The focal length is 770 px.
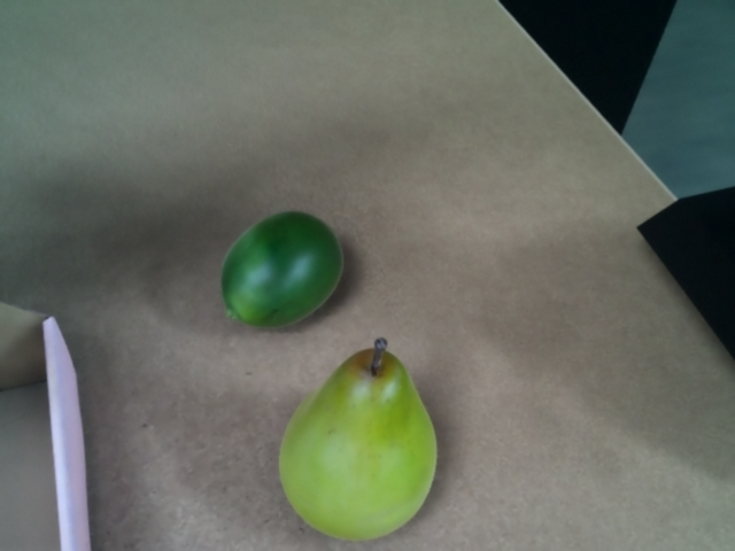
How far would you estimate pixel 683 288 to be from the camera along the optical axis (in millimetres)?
447

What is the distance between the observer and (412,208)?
0.52 m

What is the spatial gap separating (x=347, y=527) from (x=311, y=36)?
436 mm

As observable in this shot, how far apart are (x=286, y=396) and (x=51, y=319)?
0.414 ft

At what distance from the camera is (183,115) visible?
56.7 cm

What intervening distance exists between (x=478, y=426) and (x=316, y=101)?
291 millimetres

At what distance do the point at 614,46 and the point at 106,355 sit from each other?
89.2cm

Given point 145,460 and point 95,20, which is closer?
point 145,460

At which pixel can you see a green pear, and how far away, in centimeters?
(368, 471), 33.0 centimeters

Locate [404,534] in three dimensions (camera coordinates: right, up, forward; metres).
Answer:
(0.018, -0.125, 0.375)

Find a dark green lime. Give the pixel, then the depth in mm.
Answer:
[296,262], 414 mm

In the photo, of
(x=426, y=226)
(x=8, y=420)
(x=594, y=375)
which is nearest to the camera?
(x=8, y=420)

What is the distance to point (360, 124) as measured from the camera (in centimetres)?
57.3

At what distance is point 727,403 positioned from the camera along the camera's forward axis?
1.427 ft

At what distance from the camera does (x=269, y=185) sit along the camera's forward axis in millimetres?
525

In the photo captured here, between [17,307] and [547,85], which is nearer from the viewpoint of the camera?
[17,307]

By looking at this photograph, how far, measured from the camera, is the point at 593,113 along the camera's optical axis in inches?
23.63

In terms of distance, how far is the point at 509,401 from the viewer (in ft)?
1.40

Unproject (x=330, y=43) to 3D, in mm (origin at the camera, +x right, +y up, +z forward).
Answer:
(-31, 192, 639)
